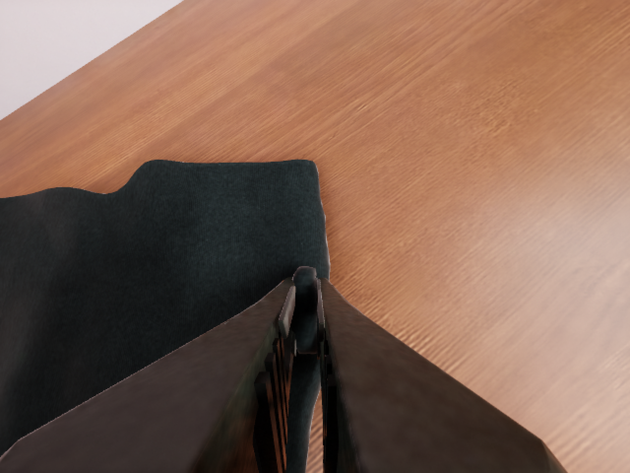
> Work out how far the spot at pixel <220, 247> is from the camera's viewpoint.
approx. 12 cm
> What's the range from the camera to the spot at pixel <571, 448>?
approx. 8 cm
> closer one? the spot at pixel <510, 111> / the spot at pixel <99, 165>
the spot at pixel <510, 111>
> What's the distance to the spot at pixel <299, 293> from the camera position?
approx. 8 cm
